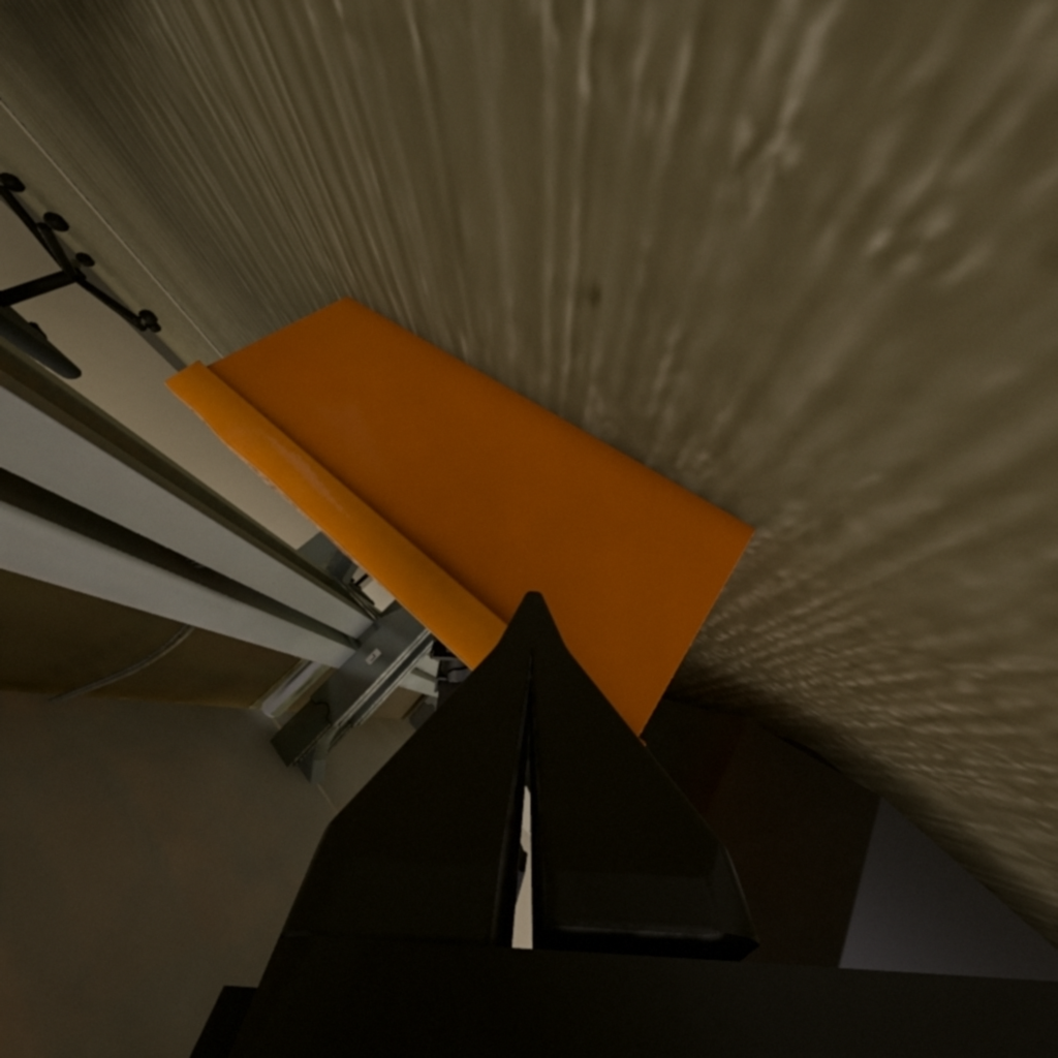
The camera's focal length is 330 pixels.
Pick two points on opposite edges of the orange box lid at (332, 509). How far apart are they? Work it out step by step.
Actual size ≈ 2.8 cm
Edges: (317, 528), (350, 490)
Size in the image = √((350 - 317)² + (528 - 490)²) = 50 px
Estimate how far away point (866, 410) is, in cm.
12.7
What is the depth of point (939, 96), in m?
0.078
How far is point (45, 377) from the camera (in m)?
0.549
